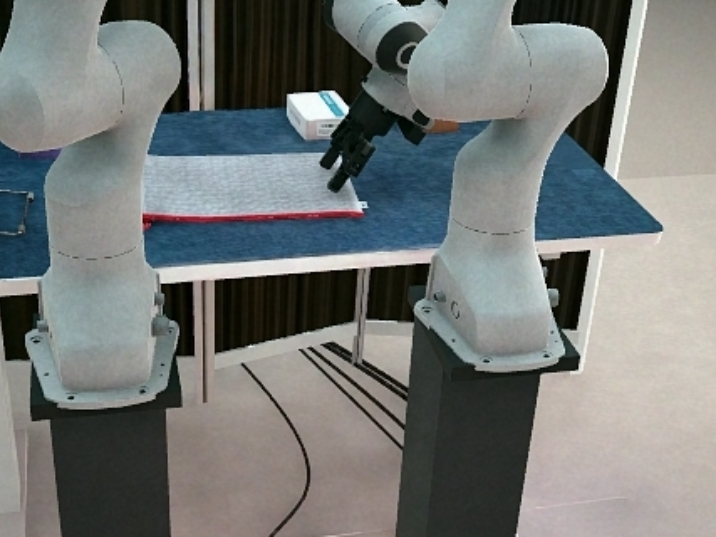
Tell me the distance from the viewpoint to pixel (x=418, y=435). Answer in feet. Round it. Tell me briefly.
Answer: It's roughly 5 feet from the lens.
Next: pixel (x=9, y=39) or pixel (x=300, y=284), which is closer to the camera? Tell me briefly.
Answer: Pixel (x=9, y=39).
How far apart, point to point, are pixel (x=472, y=526) and pixel (x=324, y=49)? Answer in feet. Round it. Tell me briefly.
Answer: Around 4 feet.
